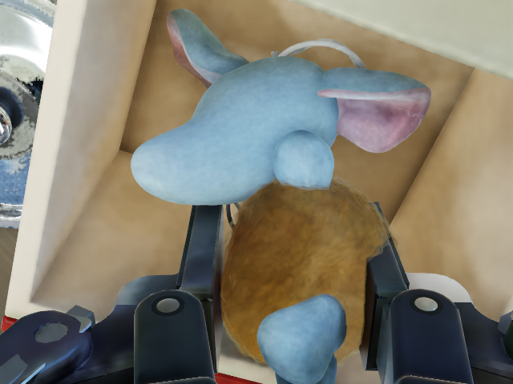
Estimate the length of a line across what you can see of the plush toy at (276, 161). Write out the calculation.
Real size ≈ 7.8 cm
Endpoints: (237, 349), (301, 42)
Size in the image = √((301 - 237)² + (349 - 42)²) = 314 px
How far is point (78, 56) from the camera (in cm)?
11.0
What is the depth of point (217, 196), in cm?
13.1
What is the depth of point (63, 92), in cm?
11.2
